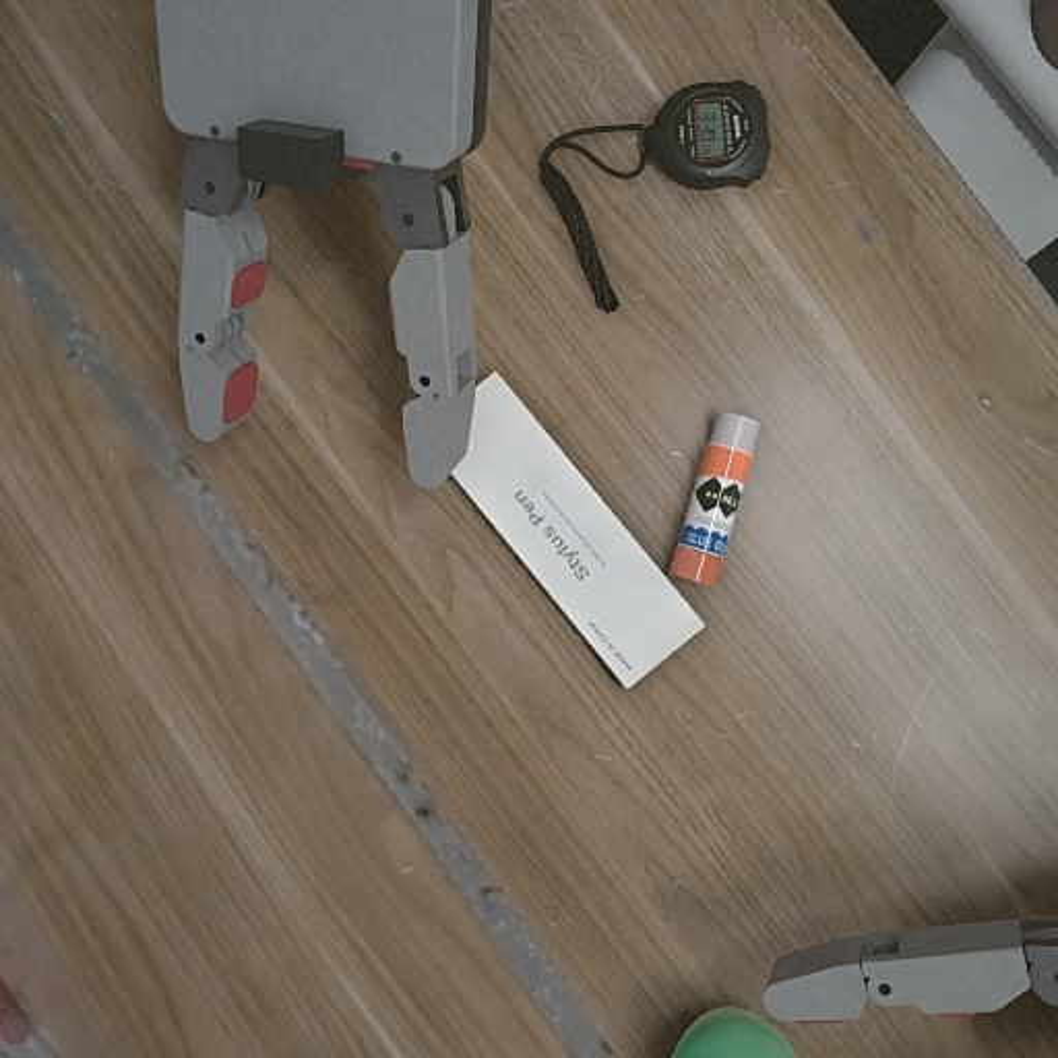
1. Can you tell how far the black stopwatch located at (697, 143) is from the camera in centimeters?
66.3 centimetres.
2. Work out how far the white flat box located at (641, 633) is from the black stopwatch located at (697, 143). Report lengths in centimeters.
28.1 centimetres.
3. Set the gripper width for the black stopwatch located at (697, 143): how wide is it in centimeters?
7.1 centimetres.
